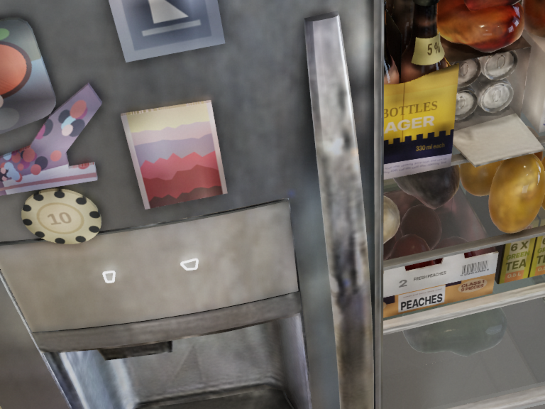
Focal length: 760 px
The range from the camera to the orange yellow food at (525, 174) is 0.998 meters.
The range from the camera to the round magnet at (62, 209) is 0.591 meters.
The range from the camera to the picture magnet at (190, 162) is 0.575 meters.
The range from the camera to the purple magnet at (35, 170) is 0.564 meters.
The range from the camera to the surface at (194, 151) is 0.569 meters.
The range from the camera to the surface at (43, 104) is 0.525 meters.
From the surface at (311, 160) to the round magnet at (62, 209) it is 0.199 meters.
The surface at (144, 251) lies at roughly 0.634 meters from the camera.
